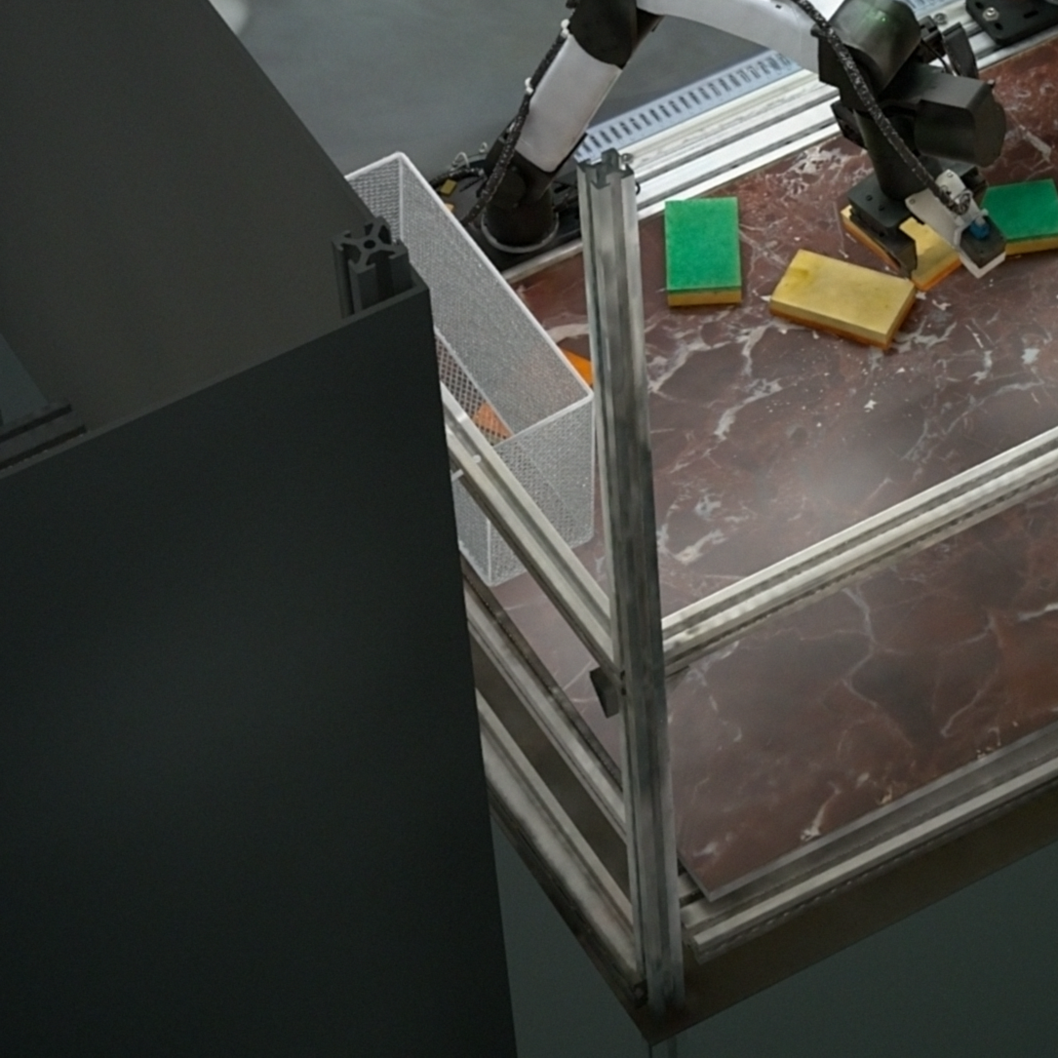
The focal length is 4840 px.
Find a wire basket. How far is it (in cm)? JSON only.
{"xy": [433, 259], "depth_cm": 412.8}
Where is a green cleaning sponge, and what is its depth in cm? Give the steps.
Position in the image: (686, 224)
Opposite edges: (666, 252), (738, 249)
Size in pixels = sqrt((738 - 666)^2 + (252 - 249)^2) = 72 px
Physical size: about 6.7 cm
Depth = focal length * physical size / size in pixels = 4840 * 6.7 / 72 = 450.4 cm
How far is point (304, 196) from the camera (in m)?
3.418
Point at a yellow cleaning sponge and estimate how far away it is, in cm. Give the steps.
Position in the image: (867, 293)
Opposite edges: (781, 279), (904, 317)
Size in pixels = sqrt((904 - 781)^2 + (317 - 279)^2) = 129 px
Physical size: about 12.0 cm
Depth = focal length * physical size / size in pixels = 4840 * 12.0 / 129 = 450.2 cm
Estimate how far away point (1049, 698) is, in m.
4.139
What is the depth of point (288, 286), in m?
3.560
